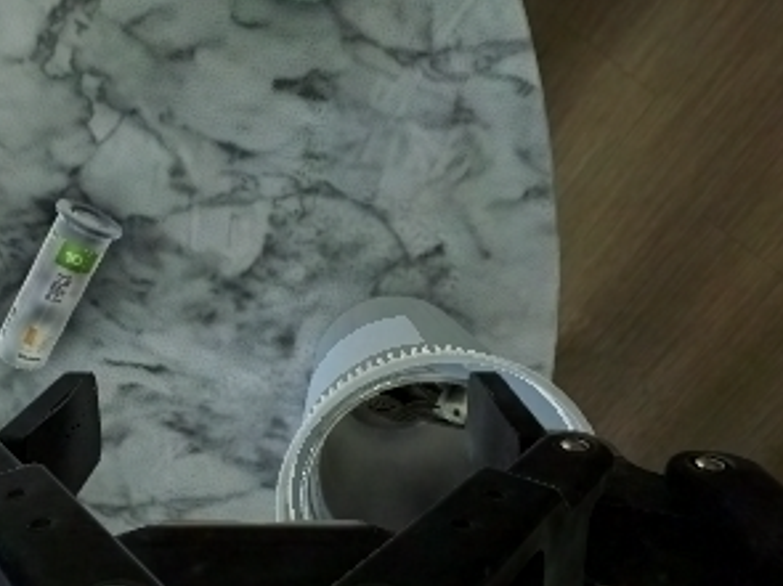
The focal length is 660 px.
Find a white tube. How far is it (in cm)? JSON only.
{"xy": [17, 338], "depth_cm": 33.0}
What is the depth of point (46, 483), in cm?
8.6
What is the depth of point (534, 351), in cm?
36.4
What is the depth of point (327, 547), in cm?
8.4
